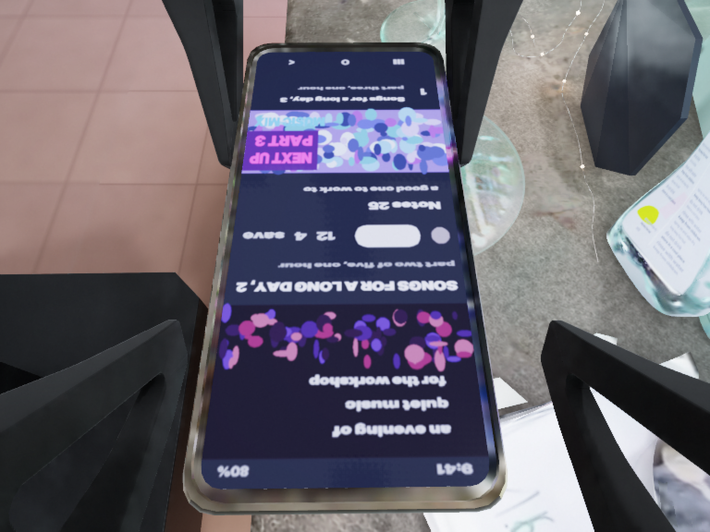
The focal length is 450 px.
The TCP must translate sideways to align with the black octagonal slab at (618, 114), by 22.9 cm right.
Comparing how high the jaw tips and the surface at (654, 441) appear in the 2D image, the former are higher.
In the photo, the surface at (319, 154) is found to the left of the gripper.
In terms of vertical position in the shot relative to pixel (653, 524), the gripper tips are further up.
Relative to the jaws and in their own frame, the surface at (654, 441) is 18.2 cm right, 15.5 cm down and 8.8 cm forward.
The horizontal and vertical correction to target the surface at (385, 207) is 0.6 cm right and 2.7 cm up.
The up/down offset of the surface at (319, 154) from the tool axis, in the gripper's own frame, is 3.8 cm up.
